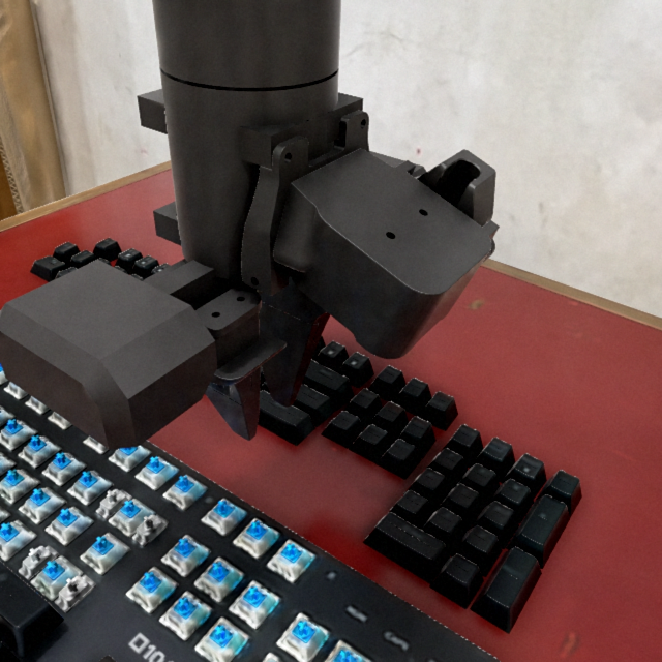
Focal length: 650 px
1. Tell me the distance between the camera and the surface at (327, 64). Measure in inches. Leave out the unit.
7.7
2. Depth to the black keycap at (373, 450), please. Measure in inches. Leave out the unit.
13.7
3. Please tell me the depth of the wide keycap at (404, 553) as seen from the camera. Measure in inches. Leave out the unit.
11.6
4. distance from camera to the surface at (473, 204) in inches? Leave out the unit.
8.4
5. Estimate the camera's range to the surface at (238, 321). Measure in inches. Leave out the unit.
8.4
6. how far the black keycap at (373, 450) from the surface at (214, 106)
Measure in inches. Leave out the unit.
8.4
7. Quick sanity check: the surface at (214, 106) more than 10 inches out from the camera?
no
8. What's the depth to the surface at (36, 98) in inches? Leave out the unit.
33.4
